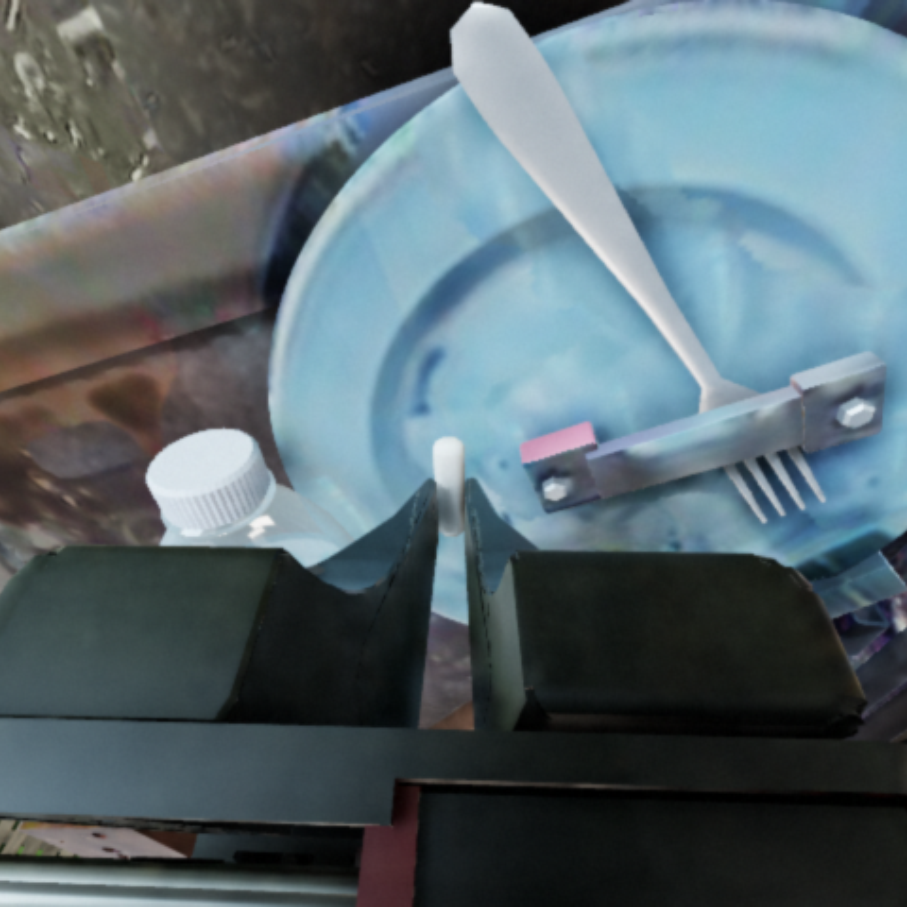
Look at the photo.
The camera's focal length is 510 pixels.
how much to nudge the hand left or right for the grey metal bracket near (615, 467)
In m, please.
0.052 m right
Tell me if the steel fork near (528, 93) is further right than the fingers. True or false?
true
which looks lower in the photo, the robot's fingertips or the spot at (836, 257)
the robot's fingertips
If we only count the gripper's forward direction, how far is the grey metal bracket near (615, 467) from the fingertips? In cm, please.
approx. 1.2 cm
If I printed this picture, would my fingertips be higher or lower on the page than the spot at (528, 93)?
lower
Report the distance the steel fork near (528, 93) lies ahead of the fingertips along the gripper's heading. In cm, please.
approx. 3.3 cm
